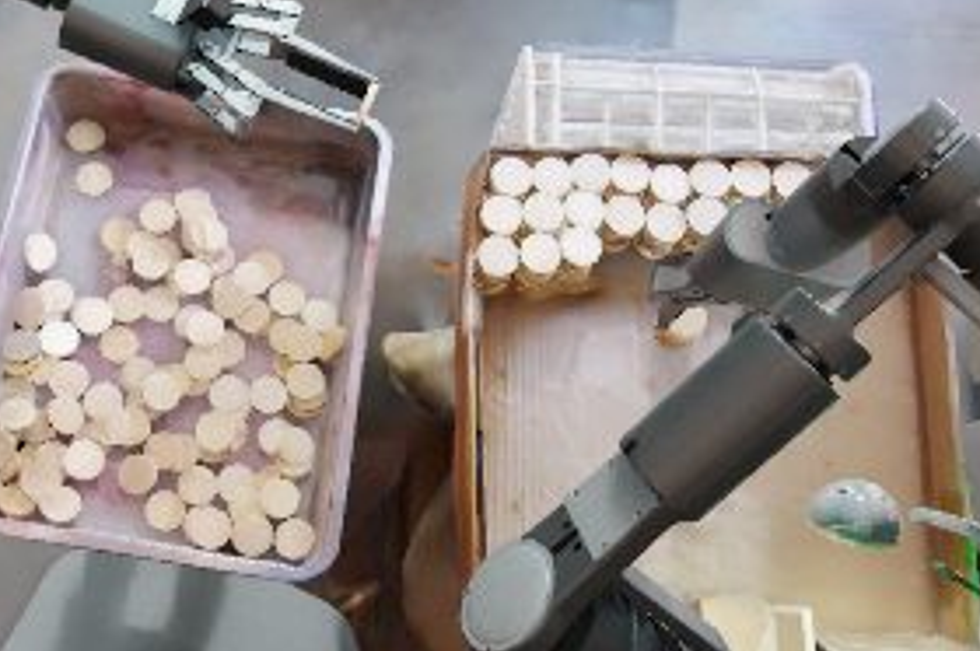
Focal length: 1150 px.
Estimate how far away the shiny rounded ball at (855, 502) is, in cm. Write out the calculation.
Actual size ≈ 4.4 cm
Edges: (855, 479), (855, 546)
Size in the image = 546 - 479 = 67 px
Distance = focal length × actual size / size in the image = 1150 × 4.4 / 67 = 75.5 cm
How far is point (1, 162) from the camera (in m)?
1.727
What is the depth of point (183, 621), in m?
1.506
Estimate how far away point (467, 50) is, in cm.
178.1
